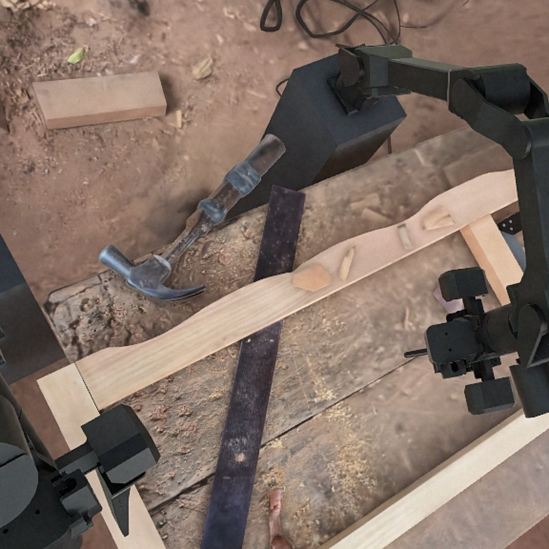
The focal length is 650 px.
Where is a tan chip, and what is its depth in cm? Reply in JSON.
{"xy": [442, 216], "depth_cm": 98.1}
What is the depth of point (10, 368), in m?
1.239
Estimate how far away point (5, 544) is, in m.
0.393
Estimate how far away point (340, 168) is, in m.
1.158
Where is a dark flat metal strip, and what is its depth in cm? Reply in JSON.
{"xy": [223, 527], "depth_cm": 80.4}
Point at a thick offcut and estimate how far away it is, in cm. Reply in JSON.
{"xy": [121, 96], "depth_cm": 160.5}
